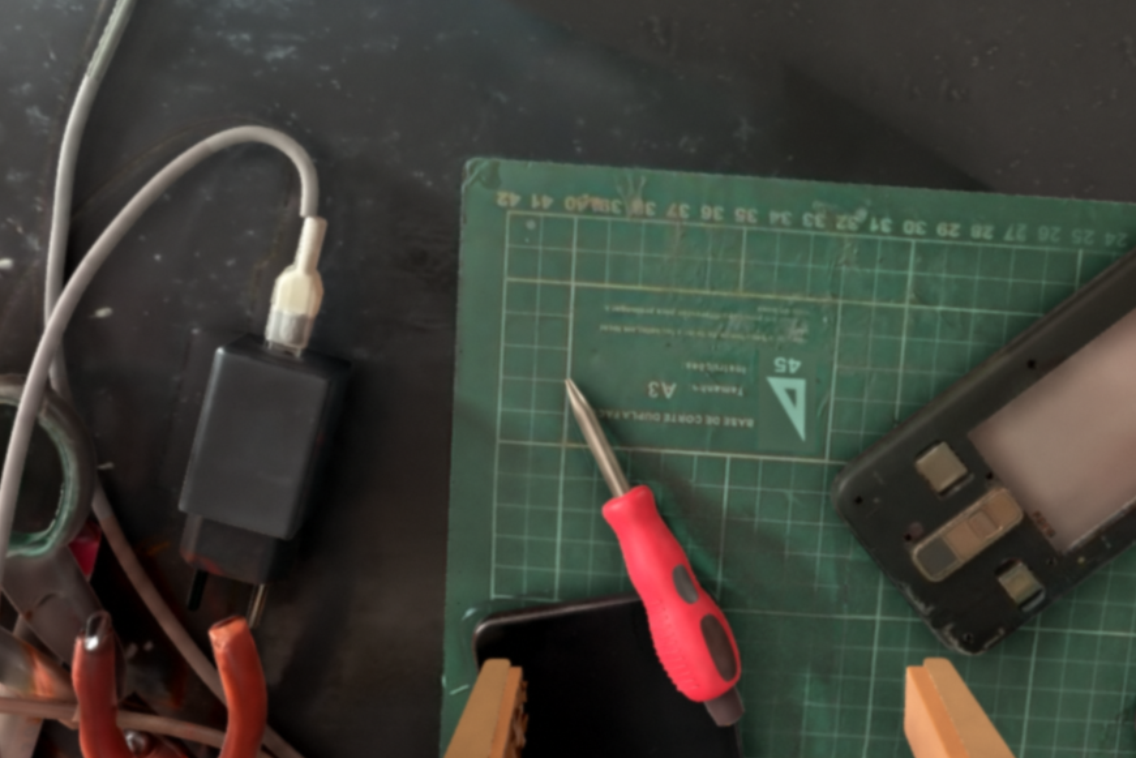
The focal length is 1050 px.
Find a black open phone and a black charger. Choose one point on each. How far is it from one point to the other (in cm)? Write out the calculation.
Black open phone: at (1132, 405), depth: about 31.6 cm
Black charger: at (262, 409), depth: about 29.8 cm
Difference across the image: about 25.6 cm
Depth difference = 31.6 - 29.8 = 1.8 cm
Total distance = sqrt(difference across the image^2 + depth difference^2) = sqrt(25.6^2 + 1.8^2) = 25.7 cm
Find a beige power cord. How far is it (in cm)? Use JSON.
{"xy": [25, 707], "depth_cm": 29.3}
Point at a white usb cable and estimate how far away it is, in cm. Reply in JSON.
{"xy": [291, 330], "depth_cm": 30.3}
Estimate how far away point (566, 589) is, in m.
0.327
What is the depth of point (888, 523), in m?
0.316
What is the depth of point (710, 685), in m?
0.297
